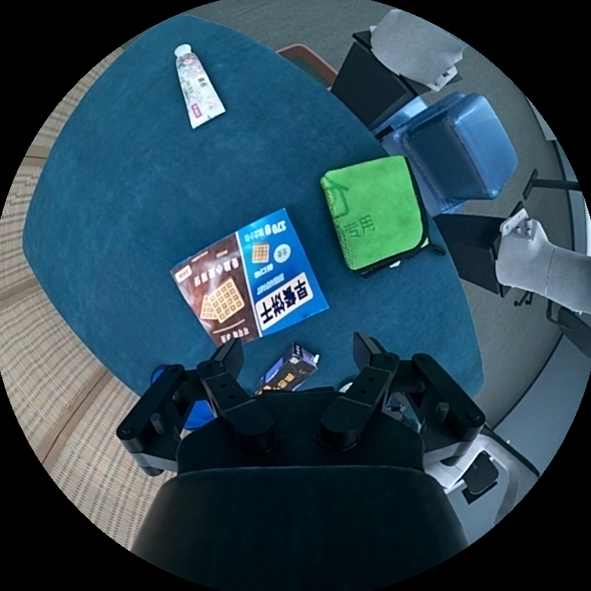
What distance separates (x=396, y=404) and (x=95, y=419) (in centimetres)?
92.5

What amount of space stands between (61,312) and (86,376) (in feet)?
1.19

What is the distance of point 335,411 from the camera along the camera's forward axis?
0.06 m

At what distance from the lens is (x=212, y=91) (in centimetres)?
18.2

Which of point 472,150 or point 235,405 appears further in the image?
point 472,150

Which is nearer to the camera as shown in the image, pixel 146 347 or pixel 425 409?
pixel 425 409

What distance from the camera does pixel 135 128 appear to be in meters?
0.19

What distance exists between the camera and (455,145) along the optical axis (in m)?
0.24

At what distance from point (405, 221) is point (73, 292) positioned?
2.077 feet

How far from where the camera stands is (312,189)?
0.853 ft

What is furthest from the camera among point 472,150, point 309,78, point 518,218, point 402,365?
point 518,218

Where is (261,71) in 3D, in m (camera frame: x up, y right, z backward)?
(0.338, -0.052, -0.184)

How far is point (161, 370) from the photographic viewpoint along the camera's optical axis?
32.4 centimetres

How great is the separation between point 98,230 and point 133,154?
0.14 metres

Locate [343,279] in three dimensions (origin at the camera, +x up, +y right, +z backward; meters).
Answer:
(0.023, 0.072, -0.307)

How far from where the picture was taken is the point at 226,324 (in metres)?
0.26

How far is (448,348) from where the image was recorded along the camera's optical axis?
1.258 ft
